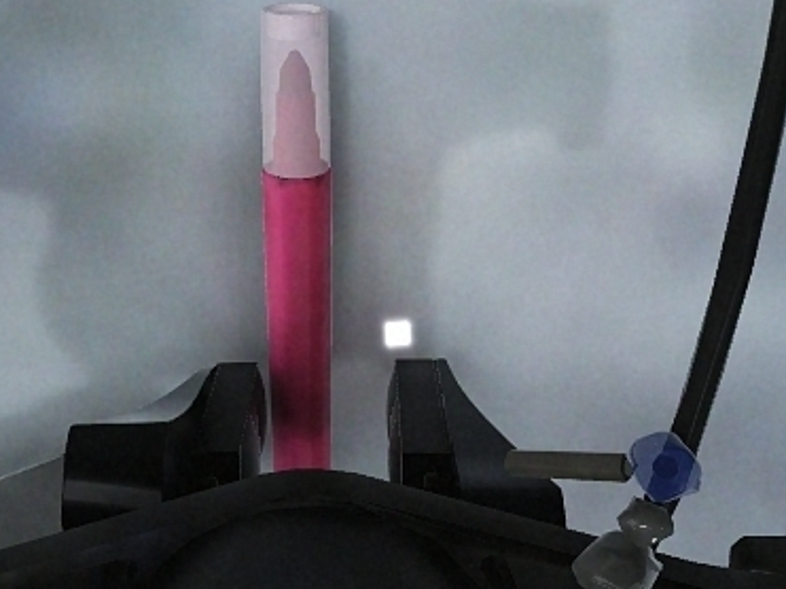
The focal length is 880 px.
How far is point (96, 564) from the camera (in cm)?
12.8
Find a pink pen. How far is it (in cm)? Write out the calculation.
Pixel: (310, 280)
Edge pixels: (267, 319), (332, 319)
Apparent size = 332 − 267 = 65 px
Real size ≈ 1.5 cm
Distance = focal length × real size ÷ apparent size = 880 × 1.5 ÷ 65 = 20.3 cm
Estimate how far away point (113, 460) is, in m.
0.149
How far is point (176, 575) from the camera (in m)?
0.121
